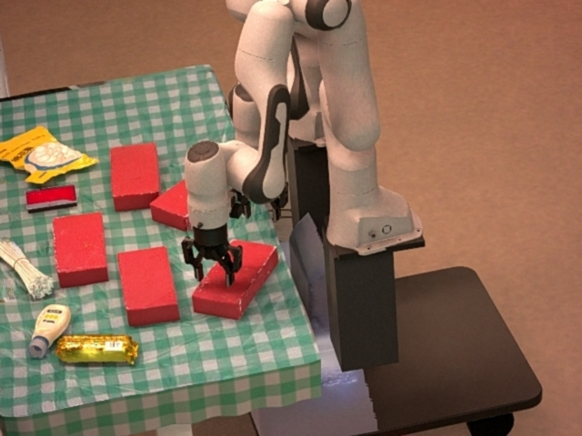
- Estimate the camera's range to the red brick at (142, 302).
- 4.25 m
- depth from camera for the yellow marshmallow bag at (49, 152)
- 4.82 m
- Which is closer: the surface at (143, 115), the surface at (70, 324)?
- the surface at (70, 324)
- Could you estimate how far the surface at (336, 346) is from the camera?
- 4.64 m
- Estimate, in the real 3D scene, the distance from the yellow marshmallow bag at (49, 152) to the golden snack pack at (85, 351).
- 0.84 m
